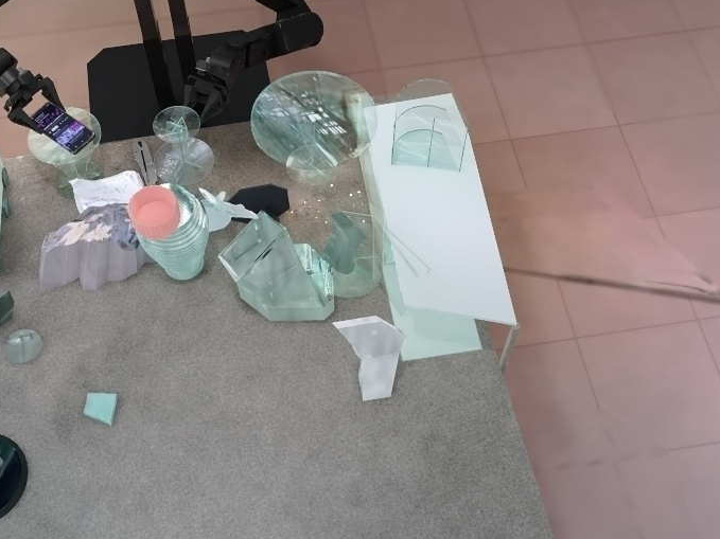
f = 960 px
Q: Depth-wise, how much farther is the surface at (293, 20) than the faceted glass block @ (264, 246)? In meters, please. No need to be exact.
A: About 0.4 m.
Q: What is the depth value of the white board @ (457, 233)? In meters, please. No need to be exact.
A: About 2.1 m.
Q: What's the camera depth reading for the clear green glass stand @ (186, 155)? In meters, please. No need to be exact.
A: About 2.3 m.
